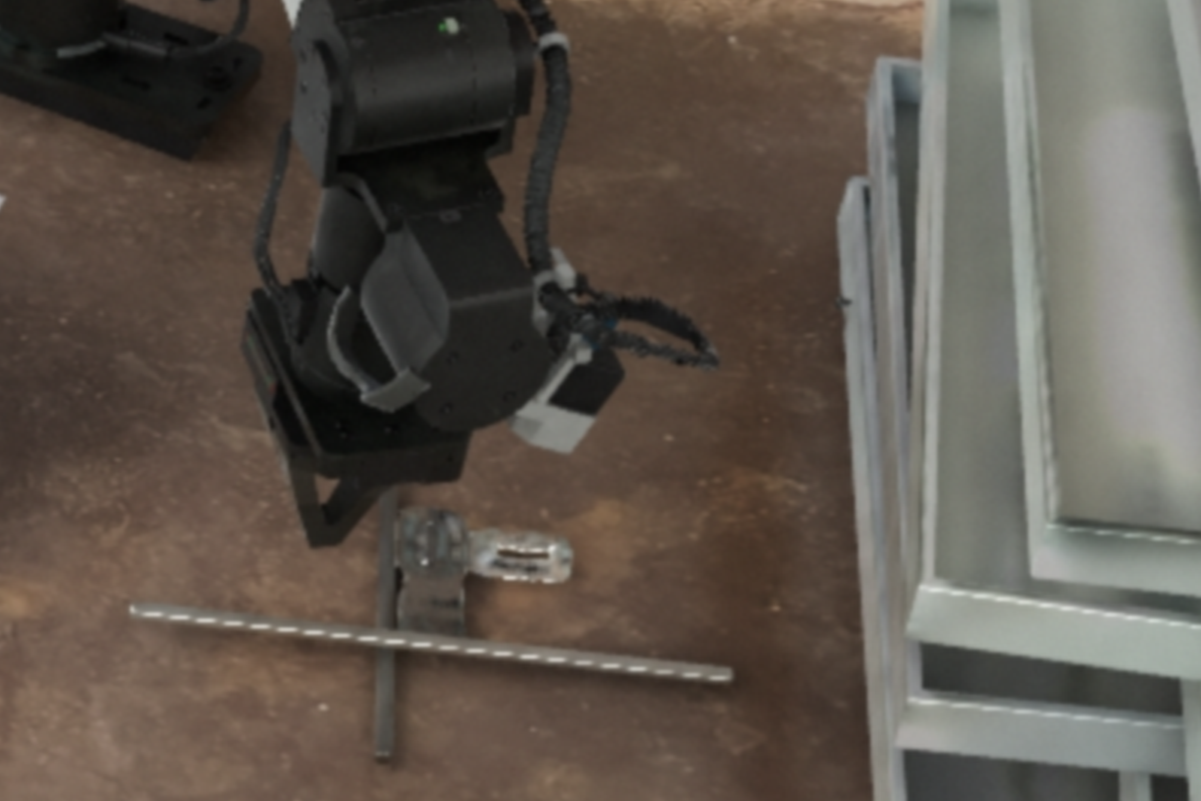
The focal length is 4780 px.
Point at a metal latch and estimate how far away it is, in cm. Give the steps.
Position in the image: (498, 568)
Endpoints: (467, 551), (572, 559)
Size in pixels = √((572 - 467)² + (559 - 551)²) = 105 px
Physical size ≈ 4.6 cm
Depth = focal length × physical size / size in pixels = 4780 × 4.6 / 105 = 209.4 cm
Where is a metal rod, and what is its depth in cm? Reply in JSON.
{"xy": [423, 626], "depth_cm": 204.6}
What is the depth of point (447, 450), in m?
1.914
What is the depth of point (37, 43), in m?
2.290
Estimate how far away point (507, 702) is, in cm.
203.0
